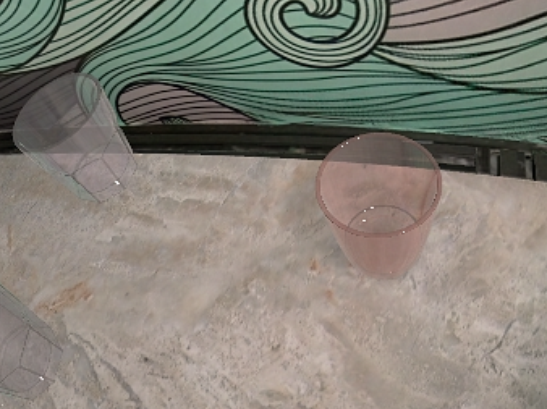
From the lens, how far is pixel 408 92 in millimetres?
443

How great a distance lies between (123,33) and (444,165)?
0.989 ft

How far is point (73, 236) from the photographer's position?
432mm

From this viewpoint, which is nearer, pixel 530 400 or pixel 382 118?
pixel 530 400

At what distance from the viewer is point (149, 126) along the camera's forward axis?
0.56m

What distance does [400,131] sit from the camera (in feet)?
1.57

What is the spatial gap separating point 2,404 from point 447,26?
1.503 feet

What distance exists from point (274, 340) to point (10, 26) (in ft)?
1.30

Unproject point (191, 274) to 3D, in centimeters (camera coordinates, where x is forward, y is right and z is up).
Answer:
(38.4, -6.1, -5.2)

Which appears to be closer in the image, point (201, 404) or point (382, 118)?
point (201, 404)

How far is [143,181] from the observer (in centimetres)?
44.6

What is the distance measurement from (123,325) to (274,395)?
129mm

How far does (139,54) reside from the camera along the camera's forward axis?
472 mm

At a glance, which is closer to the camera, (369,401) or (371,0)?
(369,401)

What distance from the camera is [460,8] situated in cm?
35.7

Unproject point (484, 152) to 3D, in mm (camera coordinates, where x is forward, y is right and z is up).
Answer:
(403, 171, 45)

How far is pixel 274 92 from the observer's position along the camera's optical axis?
1.584ft
